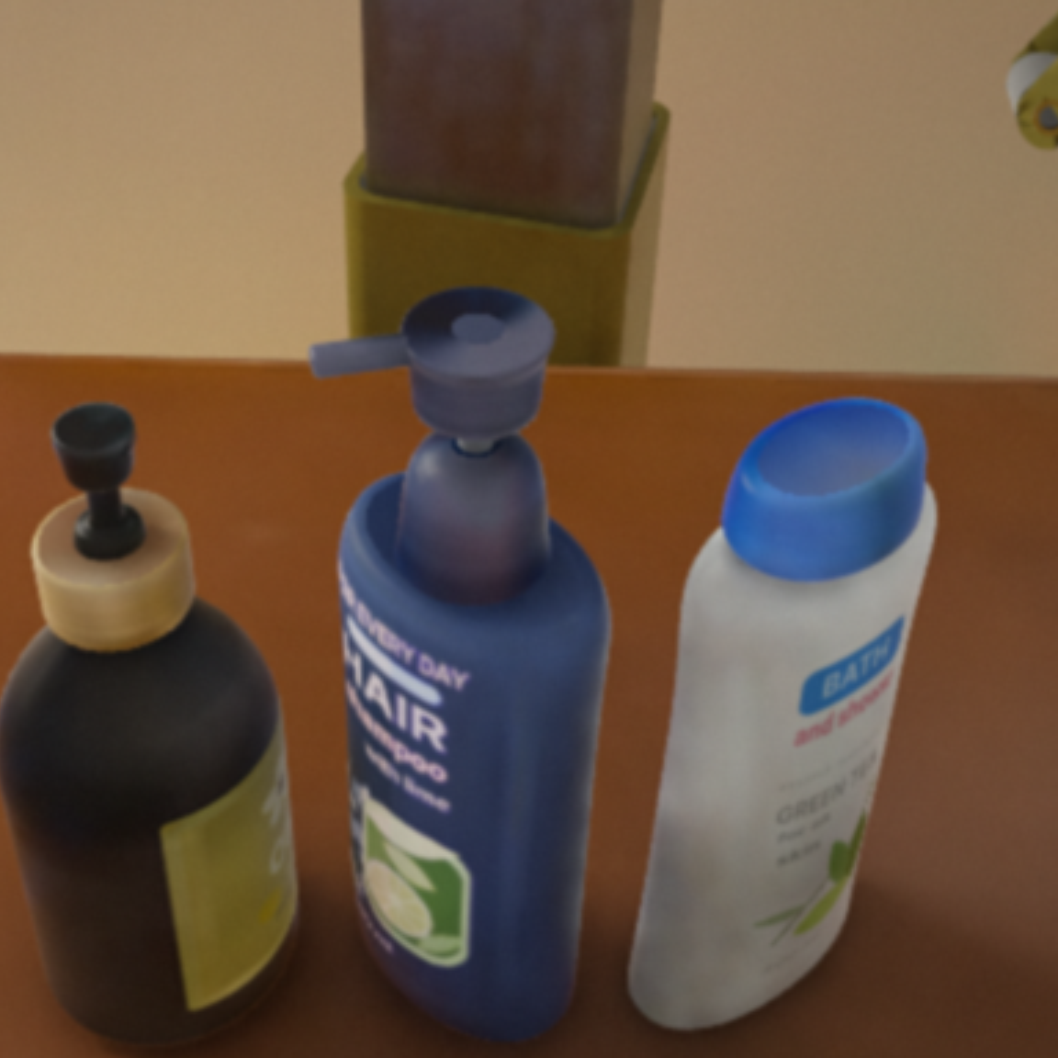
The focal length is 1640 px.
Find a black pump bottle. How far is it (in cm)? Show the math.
Location: (141, 794)
Edge pixels: (16, 854), (288, 799)
Size in the image = √((288 - 16)² + (854 - 799)²) = 278 px
Real size ≈ 7.2 cm
Distance = focal length × real size / size in the image = 1640 × 7.2 / 278 = 42.5 cm
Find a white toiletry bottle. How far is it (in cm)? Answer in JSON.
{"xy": [794, 706], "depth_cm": 41.9}
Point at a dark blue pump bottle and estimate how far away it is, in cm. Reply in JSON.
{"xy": [502, 714], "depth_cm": 39.9}
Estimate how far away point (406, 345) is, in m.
0.365
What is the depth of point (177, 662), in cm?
42.0
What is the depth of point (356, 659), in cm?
42.3
